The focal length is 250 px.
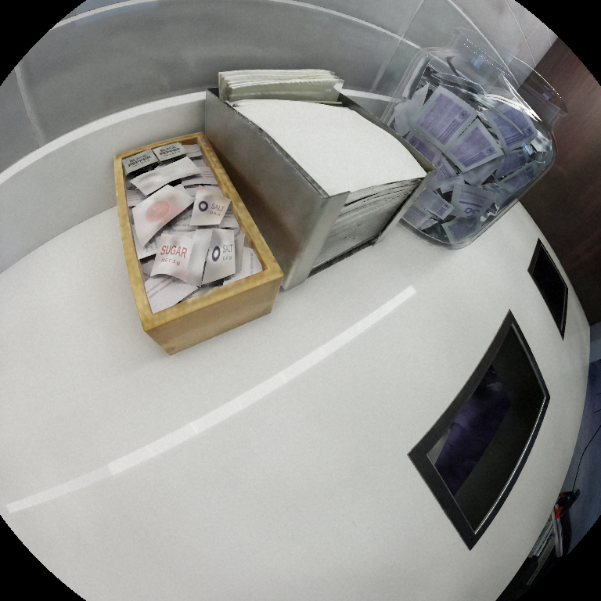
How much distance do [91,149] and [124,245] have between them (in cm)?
11.7

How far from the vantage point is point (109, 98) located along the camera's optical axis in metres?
0.12

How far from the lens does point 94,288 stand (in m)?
0.17

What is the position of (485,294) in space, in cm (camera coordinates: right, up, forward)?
(26.4, 0.8, 29.7)

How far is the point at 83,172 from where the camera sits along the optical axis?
15.1 centimetres

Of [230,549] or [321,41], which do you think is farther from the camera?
[321,41]

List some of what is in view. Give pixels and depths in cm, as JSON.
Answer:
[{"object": "sugar packet", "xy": [173, 260], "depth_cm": 13.5}, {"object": "napkin", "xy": [315, 139], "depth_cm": 15.1}, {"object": "salt packet", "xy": [214, 203], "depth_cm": 16.1}, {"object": "pepper packet", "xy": [141, 162], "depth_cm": 16.3}, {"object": "white packet", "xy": [163, 207], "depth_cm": 15.0}]

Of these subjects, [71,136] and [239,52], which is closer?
[71,136]

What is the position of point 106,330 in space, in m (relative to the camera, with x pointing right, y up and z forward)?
(-0.157, -0.024, 0.164)

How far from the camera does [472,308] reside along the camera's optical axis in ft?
0.91

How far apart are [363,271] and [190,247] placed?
0.17 m

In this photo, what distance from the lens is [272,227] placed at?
0.18 m

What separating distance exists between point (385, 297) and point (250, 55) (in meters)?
0.28

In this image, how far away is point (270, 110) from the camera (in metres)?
0.16

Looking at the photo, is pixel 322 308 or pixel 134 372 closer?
pixel 134 372

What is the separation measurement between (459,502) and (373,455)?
21.5 cm

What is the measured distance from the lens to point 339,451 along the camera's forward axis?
0.568ft

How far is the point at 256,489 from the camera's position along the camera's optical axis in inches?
5.78
